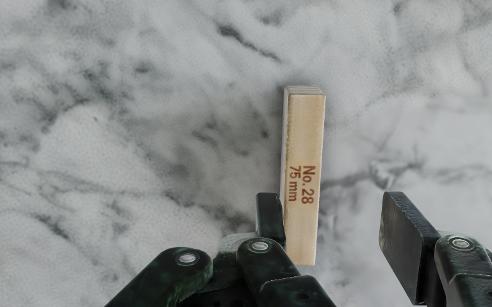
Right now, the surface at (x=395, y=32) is 3.5 inches from the gripper tips.
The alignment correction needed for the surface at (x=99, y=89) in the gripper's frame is 3.6 inches to the left and 1.4 inches up.
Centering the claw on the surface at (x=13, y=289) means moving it 5.6 inches to the left and 2.6 inches down.
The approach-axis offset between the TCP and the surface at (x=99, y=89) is 2.3 inches.
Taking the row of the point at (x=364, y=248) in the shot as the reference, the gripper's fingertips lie above it.
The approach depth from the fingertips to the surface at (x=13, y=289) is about 2.3 inches.
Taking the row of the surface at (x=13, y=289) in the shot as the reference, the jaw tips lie above it.
